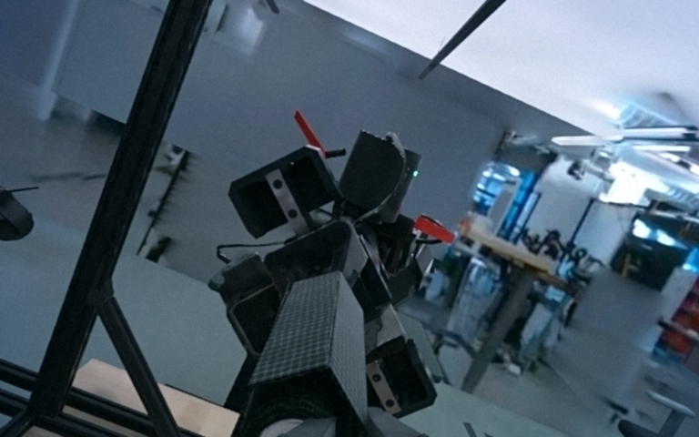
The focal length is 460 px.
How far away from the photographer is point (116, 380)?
2.502ft

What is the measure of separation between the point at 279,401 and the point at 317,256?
0.486 ft

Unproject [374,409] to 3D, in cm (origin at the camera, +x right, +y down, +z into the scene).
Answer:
(0.8, 5.9, 14.3)

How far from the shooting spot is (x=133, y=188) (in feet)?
1.841

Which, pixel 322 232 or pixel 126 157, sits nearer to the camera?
pixel 322 232

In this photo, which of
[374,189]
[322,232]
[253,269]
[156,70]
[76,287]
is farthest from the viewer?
[76,287]

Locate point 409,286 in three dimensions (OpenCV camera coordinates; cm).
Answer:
(8.6, 9.8, 66.6)

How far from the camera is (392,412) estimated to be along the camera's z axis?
0.303 metres

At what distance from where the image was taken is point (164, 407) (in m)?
0.624

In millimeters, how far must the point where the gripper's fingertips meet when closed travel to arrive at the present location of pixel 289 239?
160

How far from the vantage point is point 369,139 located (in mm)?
359

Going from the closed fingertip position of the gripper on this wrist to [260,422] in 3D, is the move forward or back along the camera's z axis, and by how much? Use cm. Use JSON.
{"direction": "back", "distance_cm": 1.8}

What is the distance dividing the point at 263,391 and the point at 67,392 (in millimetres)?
622

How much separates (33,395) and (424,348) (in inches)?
38.47

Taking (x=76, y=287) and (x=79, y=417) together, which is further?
(x=79, y=417)

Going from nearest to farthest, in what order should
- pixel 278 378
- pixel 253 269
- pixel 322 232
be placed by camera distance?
pixel 278 378 → pixel 322 232 → pixel 253 269

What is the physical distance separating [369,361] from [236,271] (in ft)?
0.355

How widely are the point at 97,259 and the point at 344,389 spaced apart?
54.4cm

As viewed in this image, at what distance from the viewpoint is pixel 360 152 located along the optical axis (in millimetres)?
363

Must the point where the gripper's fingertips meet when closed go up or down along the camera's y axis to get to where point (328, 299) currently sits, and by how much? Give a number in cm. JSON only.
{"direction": "up", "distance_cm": 3.1}

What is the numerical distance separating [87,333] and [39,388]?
3.87 inches

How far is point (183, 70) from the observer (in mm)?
544

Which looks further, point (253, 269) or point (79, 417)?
point (79, 417)

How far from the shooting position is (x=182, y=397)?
0.790 meters

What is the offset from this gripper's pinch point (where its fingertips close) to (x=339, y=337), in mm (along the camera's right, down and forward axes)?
(-4, -23, 7)

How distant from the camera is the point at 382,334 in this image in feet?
0.858

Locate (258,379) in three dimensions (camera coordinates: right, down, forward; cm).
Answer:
(-2.6, 4.6, 13.2)
